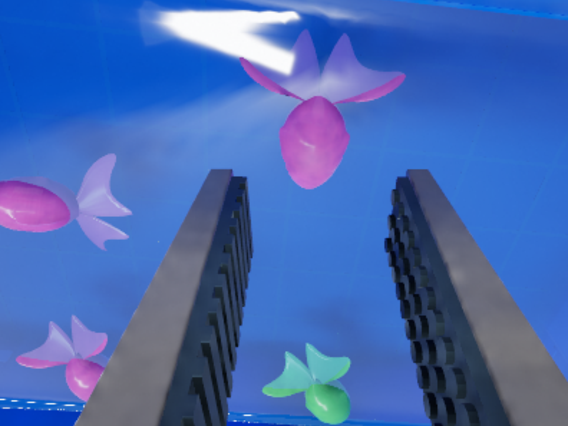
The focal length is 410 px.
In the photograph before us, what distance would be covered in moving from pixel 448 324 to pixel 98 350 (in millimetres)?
142

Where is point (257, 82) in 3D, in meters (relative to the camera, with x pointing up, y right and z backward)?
(0.030, -0.006, -0.091)

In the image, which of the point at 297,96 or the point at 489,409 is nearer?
the point at 489,409

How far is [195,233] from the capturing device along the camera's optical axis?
0.06 meters

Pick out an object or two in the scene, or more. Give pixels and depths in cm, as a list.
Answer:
- green toy fish (324, 408): 16.6 cm
- pink toy fish (306, 136): 9.4 cm

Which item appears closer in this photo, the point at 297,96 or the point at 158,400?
the point at 158,400

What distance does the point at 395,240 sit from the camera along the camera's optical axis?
7.6 cm

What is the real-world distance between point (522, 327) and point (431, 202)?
25mm

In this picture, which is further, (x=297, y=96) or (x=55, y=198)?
(x=55, y=198)

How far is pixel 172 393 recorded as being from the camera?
0.04 meters

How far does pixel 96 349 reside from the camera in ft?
0.52

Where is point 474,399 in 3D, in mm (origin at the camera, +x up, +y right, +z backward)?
(-19, 20, -44)

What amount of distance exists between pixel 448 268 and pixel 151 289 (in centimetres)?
4.0

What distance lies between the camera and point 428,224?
65mm

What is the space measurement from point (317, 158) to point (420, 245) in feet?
0.14

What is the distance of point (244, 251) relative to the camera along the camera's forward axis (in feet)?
0.25

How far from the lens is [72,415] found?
0.583ft

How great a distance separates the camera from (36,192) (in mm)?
113
